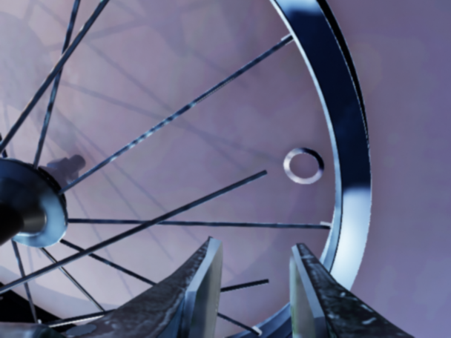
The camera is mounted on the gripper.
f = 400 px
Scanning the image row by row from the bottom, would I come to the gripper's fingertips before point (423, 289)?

no

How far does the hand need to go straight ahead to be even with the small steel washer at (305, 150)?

roughly 49 millimeters

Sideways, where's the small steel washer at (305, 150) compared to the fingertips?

right: 21 millimeters

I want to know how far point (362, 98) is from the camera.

roughly 158 millimeters

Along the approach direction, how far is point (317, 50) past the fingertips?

roughly 39 millimeters

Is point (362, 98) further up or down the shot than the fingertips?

up

